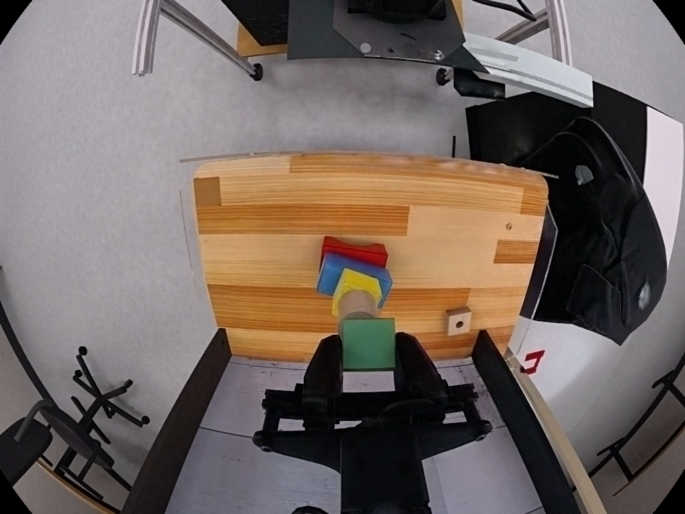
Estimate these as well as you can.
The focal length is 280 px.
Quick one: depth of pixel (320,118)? Roughly 71.2 centimetres.
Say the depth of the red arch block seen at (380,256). Roughly 25.2 centimetres.
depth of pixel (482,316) Roughly 31.4 centimetres.
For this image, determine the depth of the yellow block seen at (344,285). Roughly 19.8 centimetres.
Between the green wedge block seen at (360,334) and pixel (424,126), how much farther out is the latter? Roughly 57.0 centimetres.
